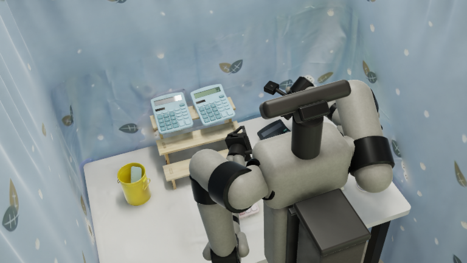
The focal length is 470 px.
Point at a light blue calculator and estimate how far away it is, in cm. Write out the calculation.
Pixel: (169, 118)
Endpoints: (154, 117), (187, 108)
Apparent size = √((187 − 154)² + (117 − 108)²) = 34 px
Physical size ≈ 12.0 cm
Depth = focal length × physical size ÷ apparent size = 470 × 12.0 ÷ 34 = 165.9 cm
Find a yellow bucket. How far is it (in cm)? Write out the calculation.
Pixel: (138, 196)
Endpoints: (126, 164), (144, 203)
Apparent size = √((144 − 126)² + (203 − 164)²) = 43 px
Physical size ≈ 14.9 cm
Depth = focal length × physical size ÷ apparent size = 470 × 14.9 ÷ 43 = 162.9 cm
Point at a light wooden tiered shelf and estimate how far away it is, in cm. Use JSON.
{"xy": [174, 146], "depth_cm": 165.1}
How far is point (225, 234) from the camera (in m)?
1.111
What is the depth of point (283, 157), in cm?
96.0
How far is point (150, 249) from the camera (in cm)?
149.1
